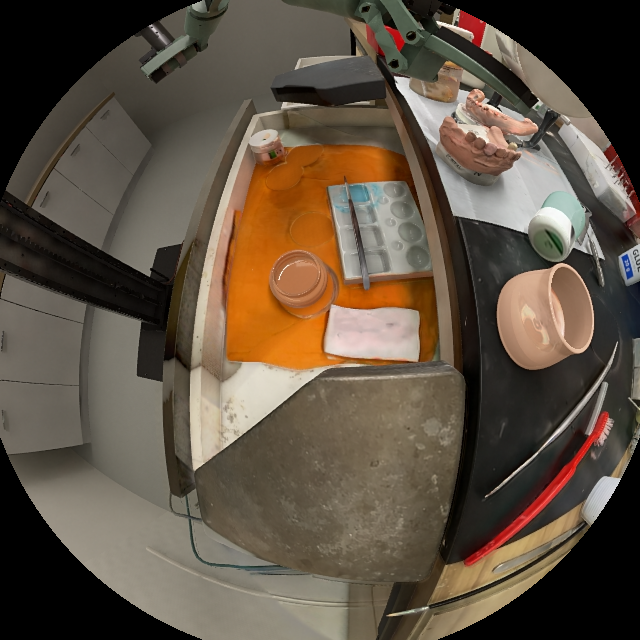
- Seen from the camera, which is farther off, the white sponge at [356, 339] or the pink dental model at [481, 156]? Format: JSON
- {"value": "white sponge"}
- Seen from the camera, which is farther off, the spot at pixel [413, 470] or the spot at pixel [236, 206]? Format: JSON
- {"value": "spot at pixel [236, 206]"}
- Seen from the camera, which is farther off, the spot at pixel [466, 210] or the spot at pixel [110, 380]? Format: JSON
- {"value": "spot at pixel [110, 380]"}
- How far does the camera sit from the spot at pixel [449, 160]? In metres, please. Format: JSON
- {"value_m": 0.135}
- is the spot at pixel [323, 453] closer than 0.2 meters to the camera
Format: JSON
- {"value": true}
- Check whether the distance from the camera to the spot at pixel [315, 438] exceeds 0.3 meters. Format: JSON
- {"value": false}
